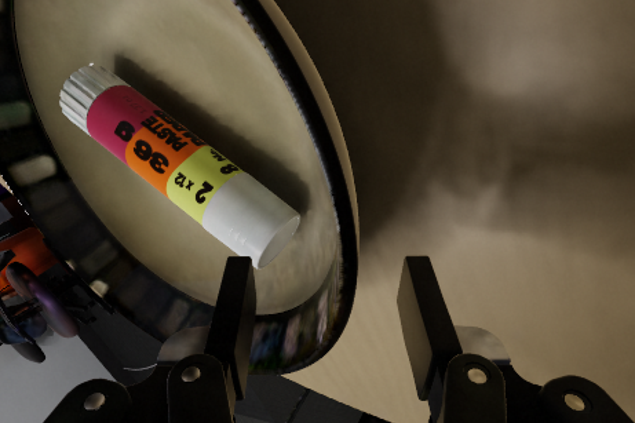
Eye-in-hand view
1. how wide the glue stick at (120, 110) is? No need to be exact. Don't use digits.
Three centimetres
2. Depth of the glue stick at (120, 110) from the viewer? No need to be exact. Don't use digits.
Seventeen centimetres
